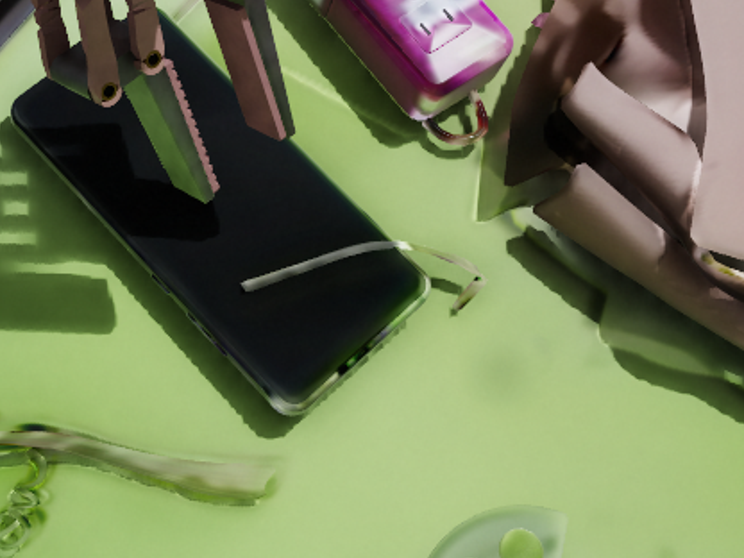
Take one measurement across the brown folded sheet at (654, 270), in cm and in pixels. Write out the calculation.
True size ~ 2.3 cm
Endpoints: (644, 287), (675, 241)
Size in the image = sqrt((675 - 644)**2 + (287 - 241)**2) = 55 px
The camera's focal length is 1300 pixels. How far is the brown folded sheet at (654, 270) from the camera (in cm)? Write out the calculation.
Distance from the camera = focal length * true size / size in the image = 1300 * 2.3 / 55 = 54.4 cm
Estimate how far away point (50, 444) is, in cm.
46.7
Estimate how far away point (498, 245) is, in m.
0.53
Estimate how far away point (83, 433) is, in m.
0.48
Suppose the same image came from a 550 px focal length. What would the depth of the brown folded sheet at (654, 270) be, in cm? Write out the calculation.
Distance from the camera = focal length * true size / size in the image = 550 * 2.3 / 55 = 23.0 cm
